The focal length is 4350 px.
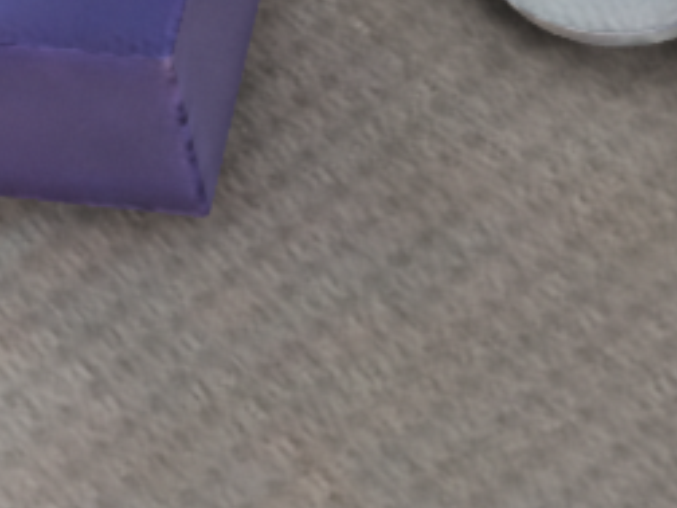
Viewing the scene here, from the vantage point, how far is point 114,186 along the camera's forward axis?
954 mm

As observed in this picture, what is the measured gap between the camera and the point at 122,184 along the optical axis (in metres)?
0.953

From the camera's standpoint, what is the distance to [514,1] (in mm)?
965

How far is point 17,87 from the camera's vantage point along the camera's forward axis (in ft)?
3.015
